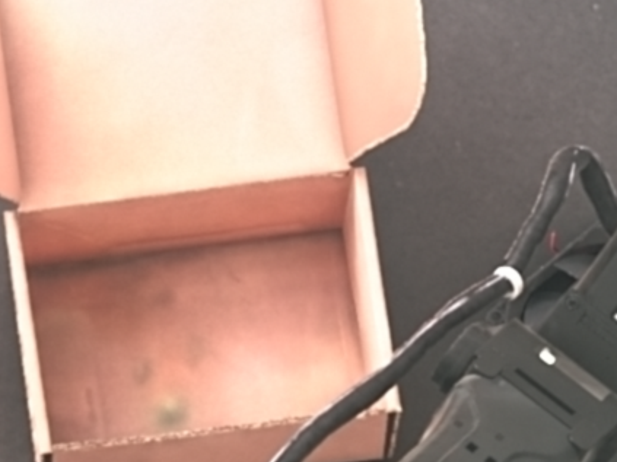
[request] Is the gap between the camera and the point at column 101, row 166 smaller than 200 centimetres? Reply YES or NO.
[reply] NO
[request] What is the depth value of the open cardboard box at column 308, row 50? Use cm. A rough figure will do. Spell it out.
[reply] Two hundred forty-three centimetres
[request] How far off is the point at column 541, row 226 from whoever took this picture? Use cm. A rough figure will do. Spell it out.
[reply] Two hundred twenty-four centimetres
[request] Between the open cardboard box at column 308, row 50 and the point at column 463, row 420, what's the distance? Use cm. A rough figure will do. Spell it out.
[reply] Thirty-six centimetres
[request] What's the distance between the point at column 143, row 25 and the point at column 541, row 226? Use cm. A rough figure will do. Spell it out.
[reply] Twenty-eight centimetres
